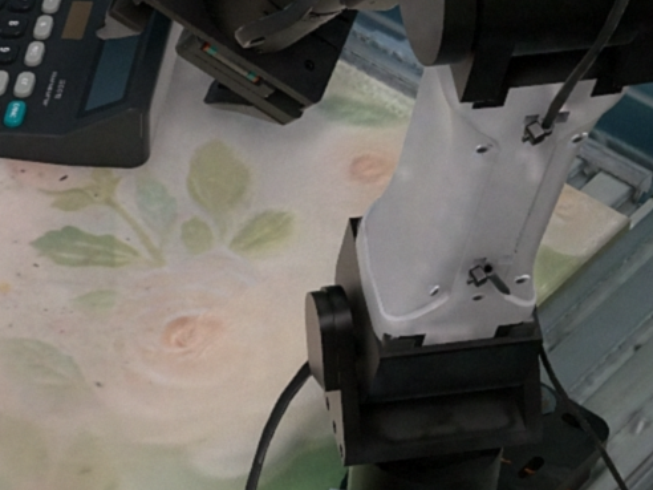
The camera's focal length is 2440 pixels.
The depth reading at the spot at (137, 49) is one thousand two hundred thirty-six millimetres.
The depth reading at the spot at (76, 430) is one thousand one hundred three millimetres.
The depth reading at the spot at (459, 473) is nine hundred ninety-four millimetres.
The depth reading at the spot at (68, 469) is one thousand eighty-six millimetres.
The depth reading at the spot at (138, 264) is one thousand one hundred eighty-one millimetres.
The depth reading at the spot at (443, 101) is eight hundred thirteen millimetres.
